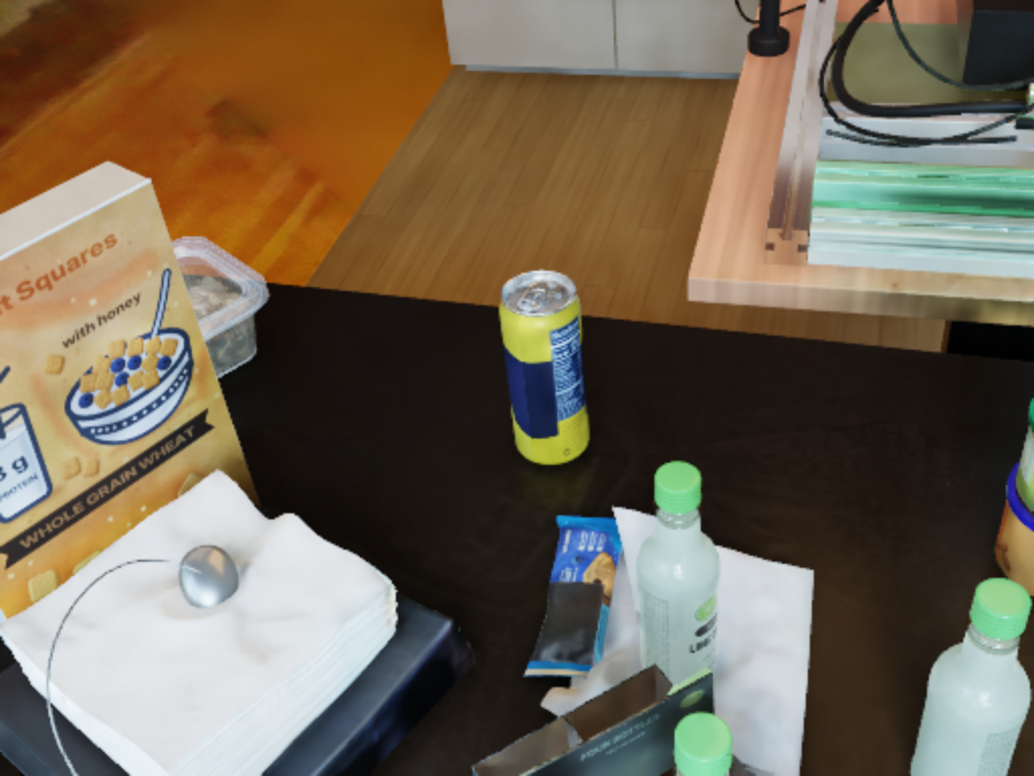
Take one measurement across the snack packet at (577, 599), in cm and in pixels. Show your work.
Actual size ≈ 4.2 cm
Edges: (549, 593), (609, 606)
Size in the image = √((609 − 549)² + (606 − 593)²) = 61 px
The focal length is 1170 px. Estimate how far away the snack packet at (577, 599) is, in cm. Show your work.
Distance from the camera = focal length × actual size / size in the image = 1170 × 4.2 / 61 = 80.6 cm
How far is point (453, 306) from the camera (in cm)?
107.5
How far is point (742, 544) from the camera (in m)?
0.820
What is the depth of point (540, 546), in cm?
83.6
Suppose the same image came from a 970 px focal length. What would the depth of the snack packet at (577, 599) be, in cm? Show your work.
Distance from the camera = focal length × actual size / size in the image = 970 × 4.2 / 61 = 66.8 cm
